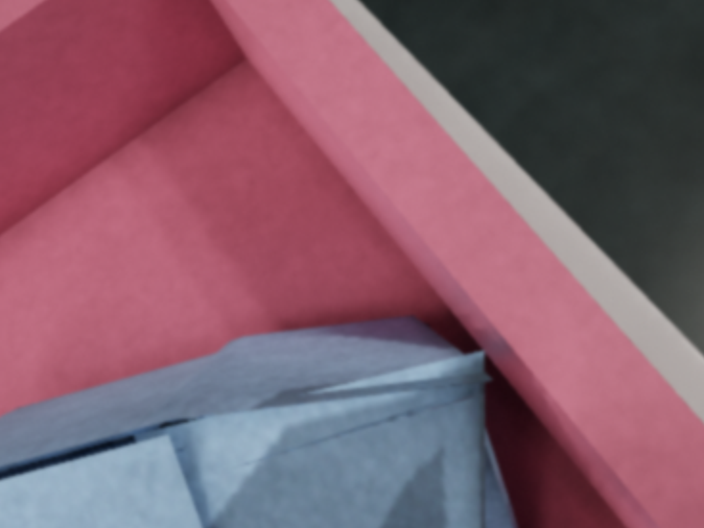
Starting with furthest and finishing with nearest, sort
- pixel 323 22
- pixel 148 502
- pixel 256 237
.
pixel 256 237 > pixel 323 22 > pixel 148 502

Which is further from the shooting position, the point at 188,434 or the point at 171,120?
the point at 171,120

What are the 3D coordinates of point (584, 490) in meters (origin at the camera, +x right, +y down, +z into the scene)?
(0.068, 0.066, 0.268)

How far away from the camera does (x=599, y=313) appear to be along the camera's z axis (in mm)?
211

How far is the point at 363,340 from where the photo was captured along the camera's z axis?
0.848ft

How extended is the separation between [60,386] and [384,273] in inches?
4.44

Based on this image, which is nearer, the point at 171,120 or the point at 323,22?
the point at 323,22

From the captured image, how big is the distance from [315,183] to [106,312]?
82mm

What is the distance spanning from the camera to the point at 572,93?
115.0 cm

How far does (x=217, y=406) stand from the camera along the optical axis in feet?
0.69

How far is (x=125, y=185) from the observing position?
0.34 metres

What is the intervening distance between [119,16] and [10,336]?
114 millimetres

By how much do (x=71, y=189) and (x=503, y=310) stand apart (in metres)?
0.19

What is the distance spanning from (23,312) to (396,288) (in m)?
0.13

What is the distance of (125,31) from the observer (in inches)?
12.13

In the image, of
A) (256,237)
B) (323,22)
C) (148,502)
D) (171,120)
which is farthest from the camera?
(171,120)

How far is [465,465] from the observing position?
207mm

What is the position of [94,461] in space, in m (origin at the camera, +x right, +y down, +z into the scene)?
(-0.055, 0.042, 0.209)

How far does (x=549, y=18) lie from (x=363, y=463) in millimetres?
1080

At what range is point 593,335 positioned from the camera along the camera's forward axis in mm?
210

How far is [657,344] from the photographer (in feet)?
0.92

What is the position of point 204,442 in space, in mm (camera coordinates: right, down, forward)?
(-32, 39, 211)
